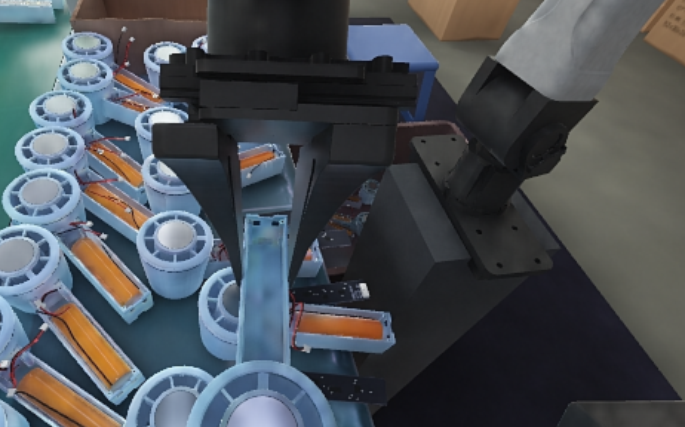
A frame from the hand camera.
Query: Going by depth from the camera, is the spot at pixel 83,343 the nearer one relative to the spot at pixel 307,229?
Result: no
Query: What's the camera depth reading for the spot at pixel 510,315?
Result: 1328 mm
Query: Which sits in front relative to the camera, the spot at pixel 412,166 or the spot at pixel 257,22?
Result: the spot at pixel 257,22
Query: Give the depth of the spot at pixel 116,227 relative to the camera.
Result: 328 mm
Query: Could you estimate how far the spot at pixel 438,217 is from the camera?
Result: 442 mm
